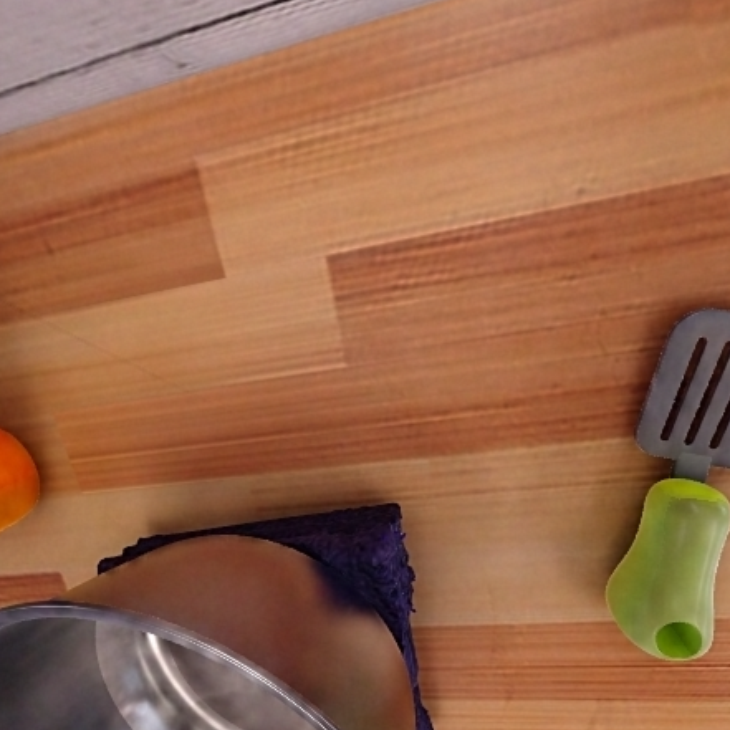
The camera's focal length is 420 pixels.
please estimate depth for the spot at <365, 548>
A. 8.5 in B. 4.0 in
Answer: B
What depth does the camera see the spatula near <641, 598> at?
A. 3.7 in B. 6.6 in C. 20.7 in D. 11.7 in
Answer: A
What's the depth to the spot at <694, 605>?
A. 1.7 in B. 3.5 in
Answer: B
The spot at <694, 605> to the spatula near <641, 598>, how far?
A. 0.4 in B. 0.9 in
Answer: A
camera to the spot at <360, 616> distance pls
A. 10.7 in B. 7.5 in C. 5.3 in D. 3.7 in
Answer: D
What's the depth of the spot at <88, 682> in this frame?
A. 3.2 in B. 2.1 in C. 7.2 in D. 4.8 in
Answer: D
Of the spot at <159, 641> and the spot at <373, 662>, is the latter farther from the camera?
A. No B. Yes
Answer: A
